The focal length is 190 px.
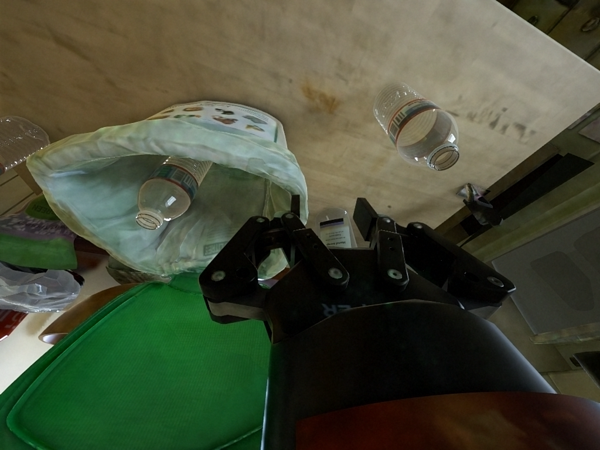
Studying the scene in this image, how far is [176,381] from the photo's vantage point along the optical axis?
0.215 metres

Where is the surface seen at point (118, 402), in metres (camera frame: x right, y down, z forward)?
(-0.184, 0.179, 0.193)

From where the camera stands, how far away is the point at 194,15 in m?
0.251

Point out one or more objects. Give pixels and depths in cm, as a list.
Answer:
- open water bottle (187, 173): 29.8 cm

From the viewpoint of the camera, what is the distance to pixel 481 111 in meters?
0.341

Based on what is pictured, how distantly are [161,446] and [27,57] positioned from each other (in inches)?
20.98

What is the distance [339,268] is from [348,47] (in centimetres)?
34.0

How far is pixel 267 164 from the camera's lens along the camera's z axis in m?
0.193

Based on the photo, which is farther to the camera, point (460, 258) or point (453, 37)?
point (453, 37)

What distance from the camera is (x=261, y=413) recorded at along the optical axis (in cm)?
19.1

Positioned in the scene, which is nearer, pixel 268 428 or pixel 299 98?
pixel 268 428

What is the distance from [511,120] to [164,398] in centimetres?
66.7

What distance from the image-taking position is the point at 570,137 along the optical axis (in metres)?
0.595

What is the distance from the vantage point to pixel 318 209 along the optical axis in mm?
516

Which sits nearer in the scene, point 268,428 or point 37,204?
point 268,428

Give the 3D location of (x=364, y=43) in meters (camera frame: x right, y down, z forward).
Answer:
(0.091, -0.258, 0.273)

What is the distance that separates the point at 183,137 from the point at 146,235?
0.187 meters

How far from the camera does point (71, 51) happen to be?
276 mm
